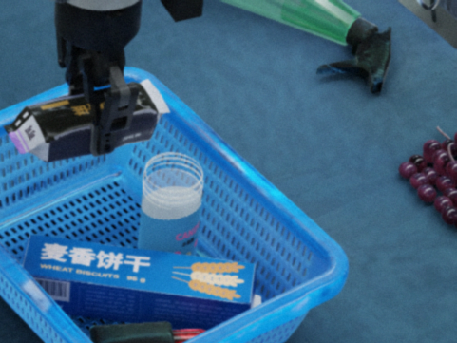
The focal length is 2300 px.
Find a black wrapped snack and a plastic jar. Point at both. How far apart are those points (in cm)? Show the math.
Black wrapped snack: at (46, 123), depth ≈ 203.2 cm
Plastic jar: at (171, 210), depth ≈ 205.7 cm
Offset across the image ≈ 13.6 cm
Depth offset = 205.7 - 203.2 = 2.5 cm
Straight-line distance = √(offset across the image² + depth offset²) = √(13.6² + 2.5²) = 13.8 cm
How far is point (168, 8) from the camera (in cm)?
196.7
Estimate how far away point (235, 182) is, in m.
2.09
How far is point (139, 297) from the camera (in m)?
2.05
